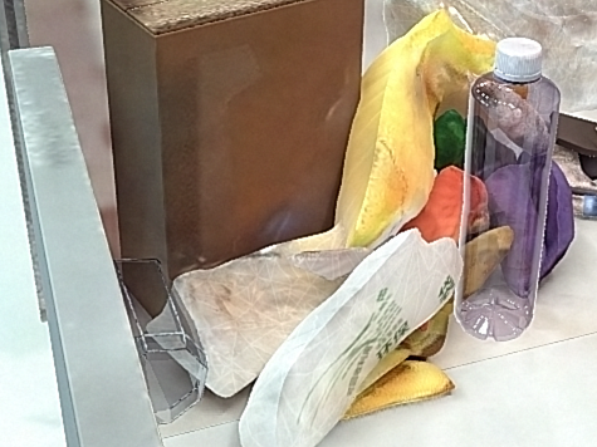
From the camera's viewpoint, the farther of the carton @ (243, 165) and the spot at (4, 271) is the spot at (4, 271).
From the camera's viewpoint, the farther of the large clear bag @ (585, 73) and the spot at (422, 317) is the large clear bag @ (585, 73).
From the camera's viewpoint, the farther of the spot at (104, 337) and the spot at (233, 201) is the spot at (233, 201).
From the camera's viewpoint, the farther of the spot at (316, 180) and the spot at (83, 145) is the spot at (83, 145).
distance from the carton @ (243, 165) to the spot at (461, 269) is roughly 180 millimeters
